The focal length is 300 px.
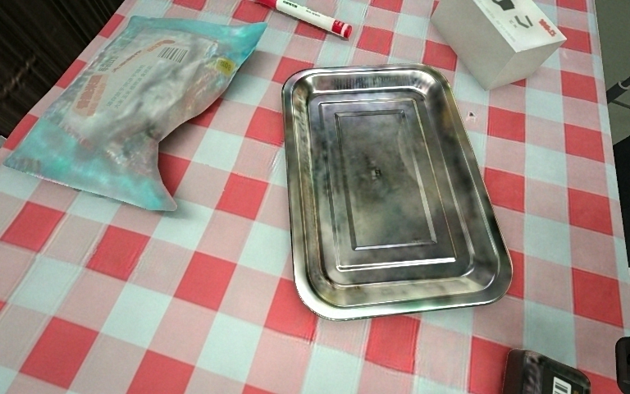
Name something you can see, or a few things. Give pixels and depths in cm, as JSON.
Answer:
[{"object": "white cardboard box", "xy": [515, 28], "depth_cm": 30.2}, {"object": "silver metal tray", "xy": [402, 241], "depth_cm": 26.5}]

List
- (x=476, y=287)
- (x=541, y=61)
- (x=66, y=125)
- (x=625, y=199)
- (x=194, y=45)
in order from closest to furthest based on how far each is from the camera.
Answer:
(x=476, y=287)
(x=66, y=125)
(x=194, y=45)
(x=541, y=61)
(x=625, y=199)

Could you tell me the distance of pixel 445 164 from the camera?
0.974 ft

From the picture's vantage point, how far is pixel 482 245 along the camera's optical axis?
0.848 ft

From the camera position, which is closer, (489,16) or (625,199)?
(489,16)

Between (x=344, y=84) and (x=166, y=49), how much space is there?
0.182m

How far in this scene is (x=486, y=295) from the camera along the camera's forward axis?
0.774 feet

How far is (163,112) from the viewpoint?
269mm

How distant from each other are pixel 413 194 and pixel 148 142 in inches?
9.66

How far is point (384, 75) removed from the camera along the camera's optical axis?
32.8cm

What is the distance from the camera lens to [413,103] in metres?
0.325

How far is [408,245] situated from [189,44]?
283 millimetres

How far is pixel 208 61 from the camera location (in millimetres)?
283

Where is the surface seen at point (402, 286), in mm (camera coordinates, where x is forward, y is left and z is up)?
(246, -73, -74)

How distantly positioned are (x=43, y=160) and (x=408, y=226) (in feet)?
1.077

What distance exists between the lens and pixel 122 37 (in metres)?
0.318

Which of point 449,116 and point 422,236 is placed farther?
point 449,116

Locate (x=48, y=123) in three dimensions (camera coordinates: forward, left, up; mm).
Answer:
(266, 239, 66)
